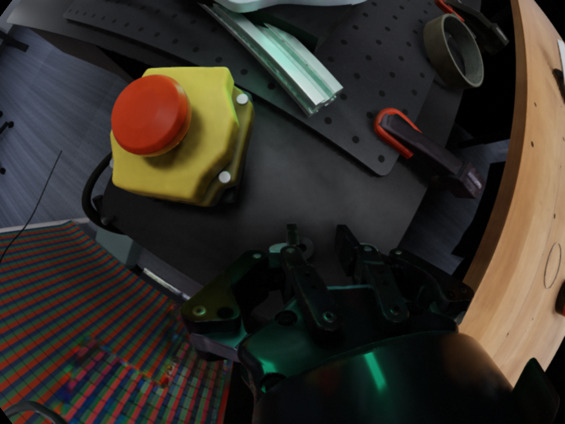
Would you say the surface at (160, 289) is behind the stop button at (163, 123), depth-wise, from the camera's view? Answer yes or no.
Answer: yes
Would you say the surface at (183, 396) is behind the surface at (324, 270), depth-wise, from the camera's view? Answer yes or no.
Answer: yes
Would you say the surface at (205, 168) is behind the surface at (306, 116), depth-wise, from the camera's view? Answer yes or no.
Answer: no
Would you say the tape roll at (453, 78) is behind the surface at (101, 135), depth-wise, from the camera's view? Answer yes or no.
Answer: no
